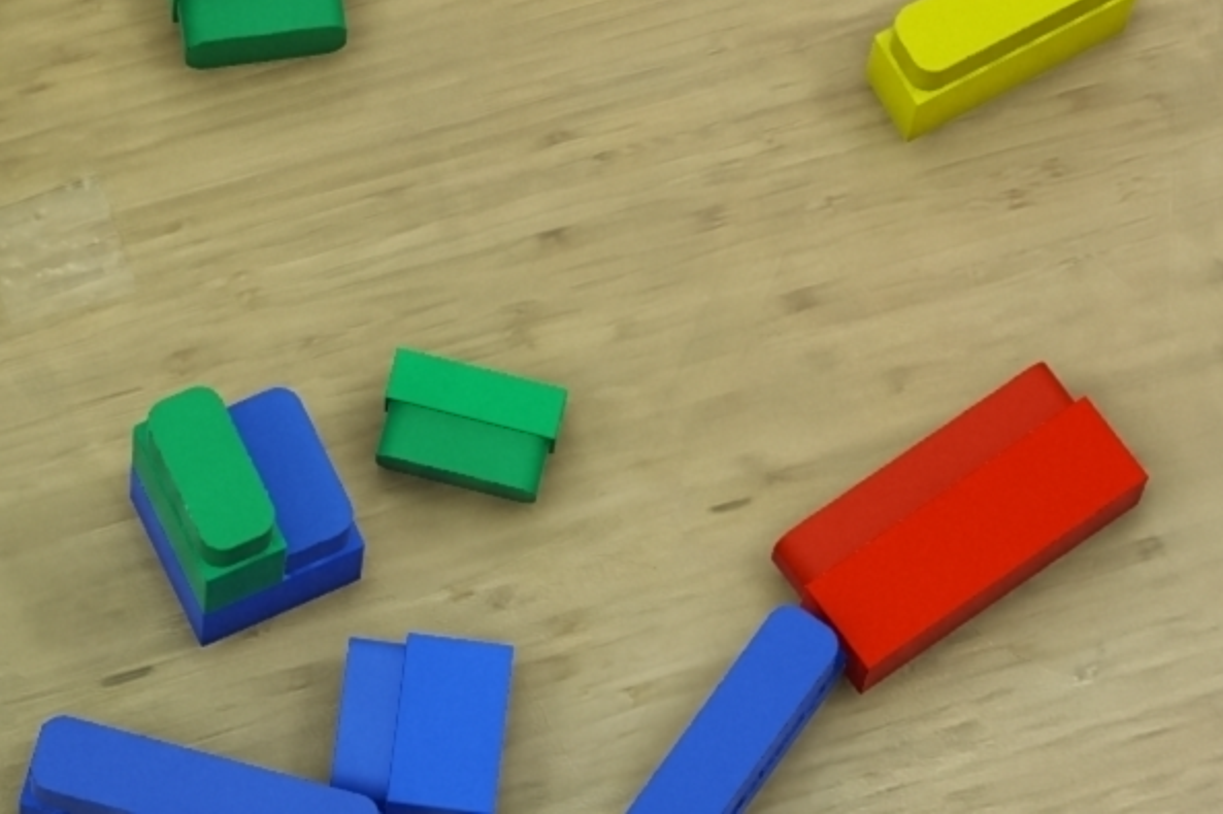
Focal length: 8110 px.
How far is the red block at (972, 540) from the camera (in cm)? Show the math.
Actual size: about 6.3 cm
Endpoints: (909, 449), (1009, 593)
Apparent size = sqrt((1009 - 909)^2 + (593 - 449)^2) = 175 px
Distance = focal length * actual size / apparent size = 8110 * 6.3 / 175 = 292.0 cm
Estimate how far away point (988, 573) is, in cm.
290.1
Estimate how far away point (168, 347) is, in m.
2.945
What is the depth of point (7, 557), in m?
2.910
